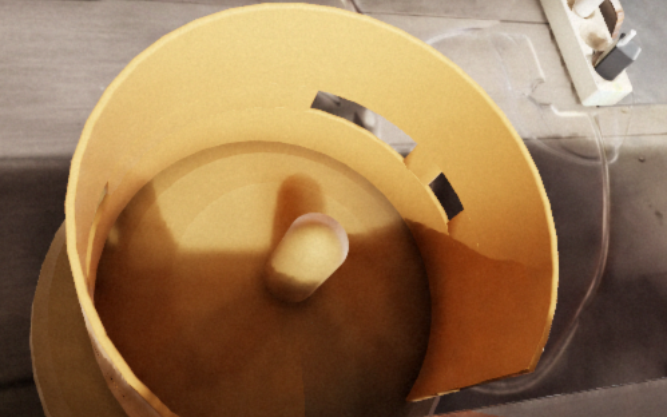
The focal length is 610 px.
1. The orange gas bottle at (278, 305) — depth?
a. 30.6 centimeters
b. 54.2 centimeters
a. 30.6 centimeters
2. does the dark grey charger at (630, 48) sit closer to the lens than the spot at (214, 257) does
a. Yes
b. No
b. No
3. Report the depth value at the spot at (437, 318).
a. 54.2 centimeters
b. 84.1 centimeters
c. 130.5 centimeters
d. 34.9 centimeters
d. 34.9 centimeters
